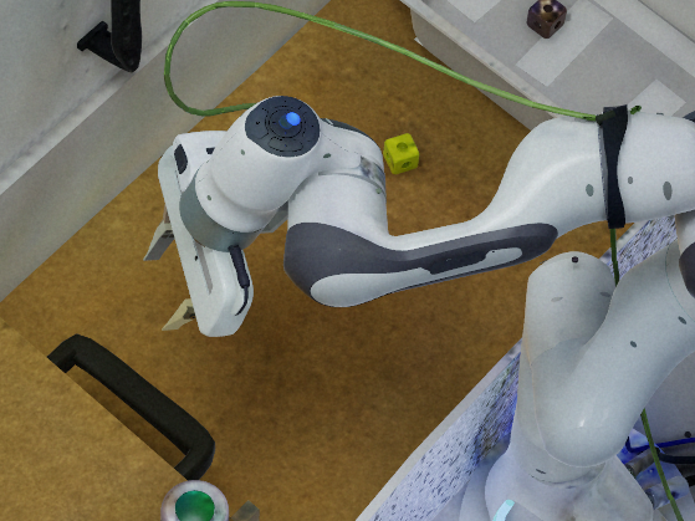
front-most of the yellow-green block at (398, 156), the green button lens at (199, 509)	The green button lens
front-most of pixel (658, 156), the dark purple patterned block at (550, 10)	Pixel (658, 156)
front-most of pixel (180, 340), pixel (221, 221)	Pixel (221, 221)
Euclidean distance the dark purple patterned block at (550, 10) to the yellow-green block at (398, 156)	0.29 m
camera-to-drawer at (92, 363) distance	3.21 m
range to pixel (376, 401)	3.38 m
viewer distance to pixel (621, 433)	3.16 m
